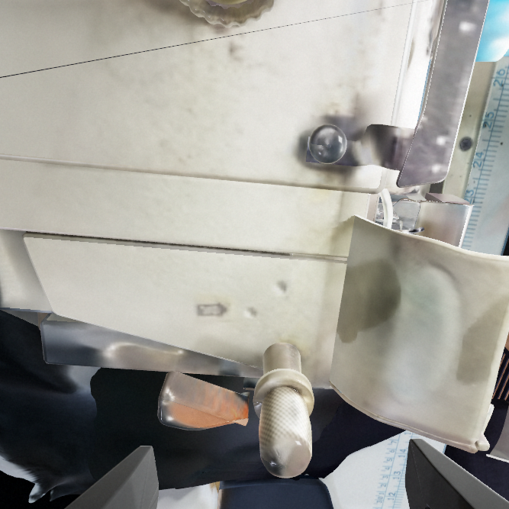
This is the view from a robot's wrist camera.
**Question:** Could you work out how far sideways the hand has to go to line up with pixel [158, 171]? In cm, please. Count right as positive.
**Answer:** -3.1

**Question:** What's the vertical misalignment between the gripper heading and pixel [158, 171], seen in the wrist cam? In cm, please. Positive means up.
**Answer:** +6.0

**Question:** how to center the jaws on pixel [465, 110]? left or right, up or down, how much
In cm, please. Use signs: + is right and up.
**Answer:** [+12.3, +6.2]

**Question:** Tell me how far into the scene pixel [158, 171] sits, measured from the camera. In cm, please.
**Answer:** 12.8

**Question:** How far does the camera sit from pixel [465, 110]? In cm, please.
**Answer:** 31.6

